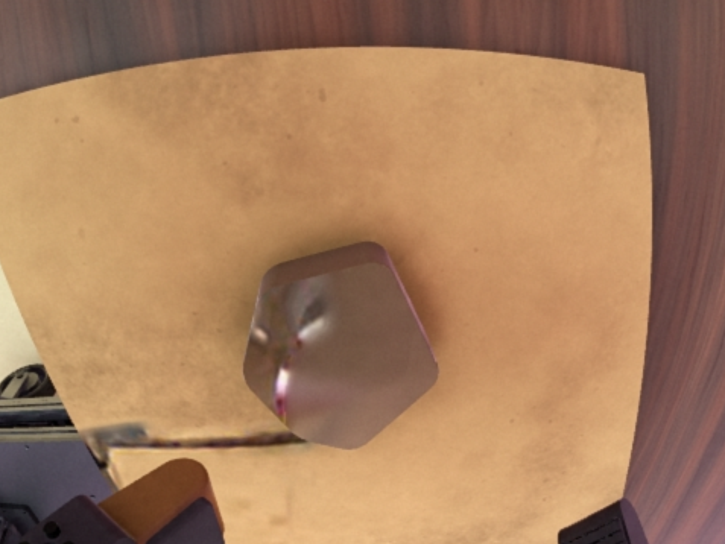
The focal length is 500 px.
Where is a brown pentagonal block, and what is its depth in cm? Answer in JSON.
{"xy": [322, 330], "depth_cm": 15.7}
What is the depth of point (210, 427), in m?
0.20
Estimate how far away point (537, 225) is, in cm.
16.2
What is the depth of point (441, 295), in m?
0.17
